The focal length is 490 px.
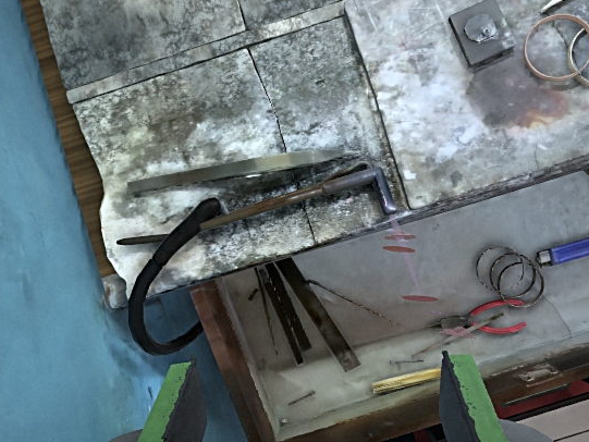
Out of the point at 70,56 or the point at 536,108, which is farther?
the point at 70,56

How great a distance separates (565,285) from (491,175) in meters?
0.291

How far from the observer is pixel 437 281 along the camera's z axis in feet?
2.187

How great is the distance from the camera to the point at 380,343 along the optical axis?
2.211 ft

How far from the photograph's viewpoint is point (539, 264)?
0.650 meters

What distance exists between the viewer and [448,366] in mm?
135

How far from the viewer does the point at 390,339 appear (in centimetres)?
67.3

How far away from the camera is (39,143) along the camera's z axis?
0.526m

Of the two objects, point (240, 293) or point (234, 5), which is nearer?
point (234, 5)

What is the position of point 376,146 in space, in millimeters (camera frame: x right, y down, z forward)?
(83, -75, 495)

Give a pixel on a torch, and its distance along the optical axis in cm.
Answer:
[175, 240], 49.3 cm

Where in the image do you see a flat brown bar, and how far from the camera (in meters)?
[345,360], 0.675 meters

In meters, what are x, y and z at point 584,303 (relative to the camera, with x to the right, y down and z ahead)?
(0.400, 0.114, 0.650)

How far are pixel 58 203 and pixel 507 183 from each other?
1.507 feet

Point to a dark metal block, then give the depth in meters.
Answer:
[485,25], 0.467 meters

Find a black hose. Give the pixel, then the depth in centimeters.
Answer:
(143, 334), 50.8 centimeters

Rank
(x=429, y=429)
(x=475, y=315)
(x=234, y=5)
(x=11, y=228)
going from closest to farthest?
1. (x=11, y=228)
2. (x=234, y=5)
3. (x=475, y=315)
4. (x=429, y=429)

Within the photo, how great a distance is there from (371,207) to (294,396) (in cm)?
33.7

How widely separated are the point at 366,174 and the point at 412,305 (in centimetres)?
26.8

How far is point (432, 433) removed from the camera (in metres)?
0.912

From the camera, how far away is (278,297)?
26.82 inches
